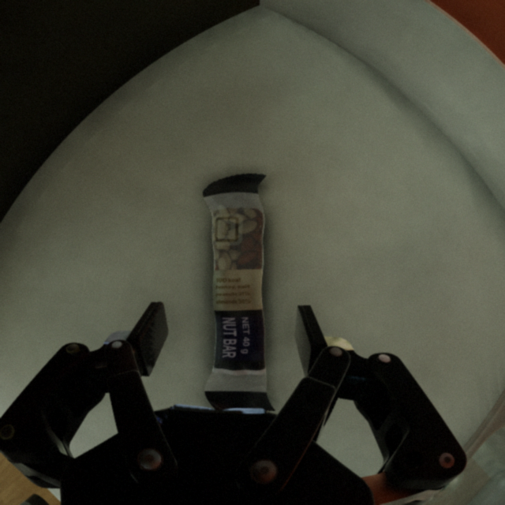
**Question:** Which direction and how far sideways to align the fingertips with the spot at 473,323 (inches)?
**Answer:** right by 8.6

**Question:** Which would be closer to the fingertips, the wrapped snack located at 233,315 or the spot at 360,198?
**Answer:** wrapped snack located at 233,315

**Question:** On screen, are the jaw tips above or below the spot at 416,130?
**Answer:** below

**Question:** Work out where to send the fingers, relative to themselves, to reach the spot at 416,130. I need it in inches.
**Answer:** right by 6.7; up by 5.0; forward by 3.9

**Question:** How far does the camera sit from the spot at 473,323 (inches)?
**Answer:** 6.9

